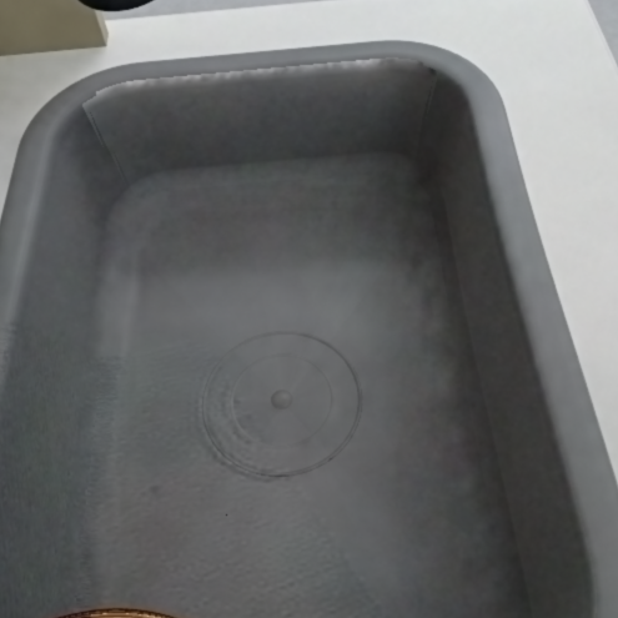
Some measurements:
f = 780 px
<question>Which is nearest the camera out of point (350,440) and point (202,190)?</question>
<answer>point (350,440)</answer>
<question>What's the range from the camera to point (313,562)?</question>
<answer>263 millimetres</answer>
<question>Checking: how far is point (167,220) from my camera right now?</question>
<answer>348 millimetres</answer>
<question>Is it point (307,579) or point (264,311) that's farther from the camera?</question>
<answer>point (264,311)</answer>
